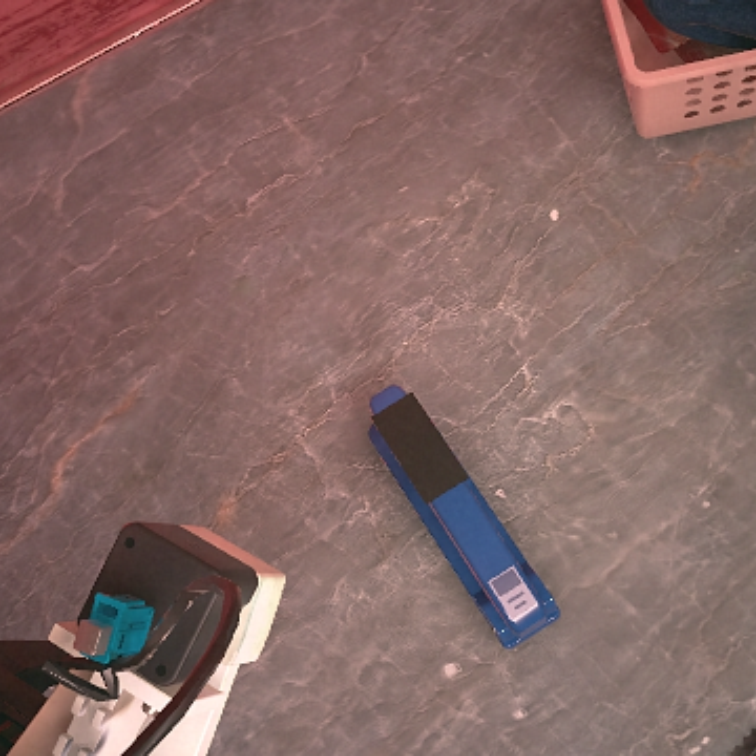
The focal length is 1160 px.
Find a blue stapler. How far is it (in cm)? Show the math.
Pixel: (490, 563)
Edges: (380, 392), (535, 633)
Size in pixels = √((535 − 380)² + (633 − 392)²) = 287 px
True size ≈ 15.4 cm
Distance from the camera = focal length × true size ÷ size in pixels = 1160 × 15.4 ÷ 287 = 62.2 cm
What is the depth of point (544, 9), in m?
0.780
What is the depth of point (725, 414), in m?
0.662
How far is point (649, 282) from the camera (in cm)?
69.8
